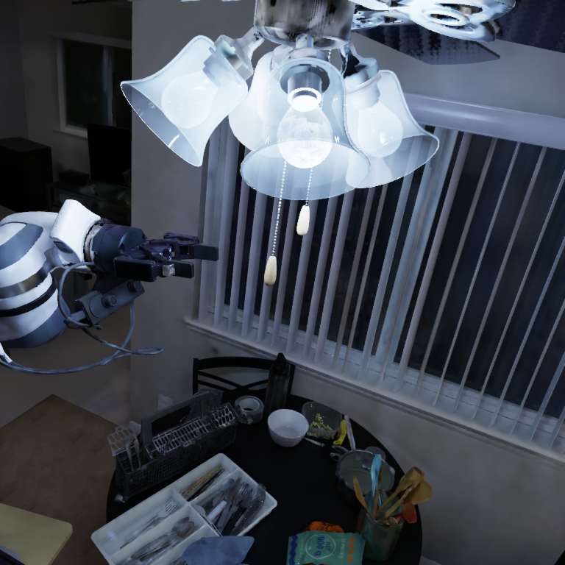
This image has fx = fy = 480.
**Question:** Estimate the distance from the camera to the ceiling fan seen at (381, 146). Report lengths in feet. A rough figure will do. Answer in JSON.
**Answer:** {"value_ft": 2}

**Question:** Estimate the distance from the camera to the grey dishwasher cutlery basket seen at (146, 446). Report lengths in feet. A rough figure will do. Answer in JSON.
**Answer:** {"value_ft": 5}

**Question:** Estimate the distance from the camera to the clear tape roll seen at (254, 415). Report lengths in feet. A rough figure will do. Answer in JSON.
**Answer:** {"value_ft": 6}

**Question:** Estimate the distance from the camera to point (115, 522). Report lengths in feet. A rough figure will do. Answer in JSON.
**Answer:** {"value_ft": 5}

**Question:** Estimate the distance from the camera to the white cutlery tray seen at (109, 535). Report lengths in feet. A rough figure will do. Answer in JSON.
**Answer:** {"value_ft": 5}

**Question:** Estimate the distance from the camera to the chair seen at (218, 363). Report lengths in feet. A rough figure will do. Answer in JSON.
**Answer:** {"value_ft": 7}

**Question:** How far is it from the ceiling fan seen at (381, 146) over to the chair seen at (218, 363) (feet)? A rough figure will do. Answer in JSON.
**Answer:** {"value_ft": 6}

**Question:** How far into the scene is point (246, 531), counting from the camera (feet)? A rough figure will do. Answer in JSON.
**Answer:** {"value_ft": 5}

